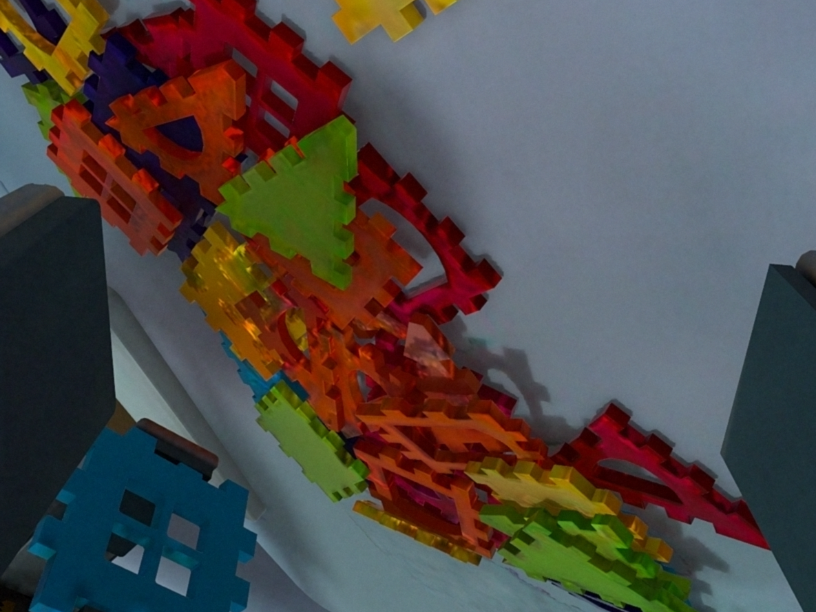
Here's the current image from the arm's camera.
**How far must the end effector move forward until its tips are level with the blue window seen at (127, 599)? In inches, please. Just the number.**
2.5

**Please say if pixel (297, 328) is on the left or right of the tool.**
left

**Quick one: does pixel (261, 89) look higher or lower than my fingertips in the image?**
higher

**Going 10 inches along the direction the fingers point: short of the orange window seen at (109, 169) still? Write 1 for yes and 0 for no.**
0

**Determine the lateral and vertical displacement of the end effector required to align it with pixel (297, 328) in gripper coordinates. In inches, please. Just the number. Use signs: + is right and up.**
(-1.8, -3.3)

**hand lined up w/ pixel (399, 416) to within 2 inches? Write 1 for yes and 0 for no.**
0

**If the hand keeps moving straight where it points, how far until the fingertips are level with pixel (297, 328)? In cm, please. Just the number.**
18.1

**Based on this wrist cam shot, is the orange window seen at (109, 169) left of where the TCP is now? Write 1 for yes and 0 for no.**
1

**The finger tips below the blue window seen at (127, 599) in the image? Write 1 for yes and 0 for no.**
0

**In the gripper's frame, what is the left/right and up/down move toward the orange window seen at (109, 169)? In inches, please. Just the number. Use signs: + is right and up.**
(-4.1, -1.3)

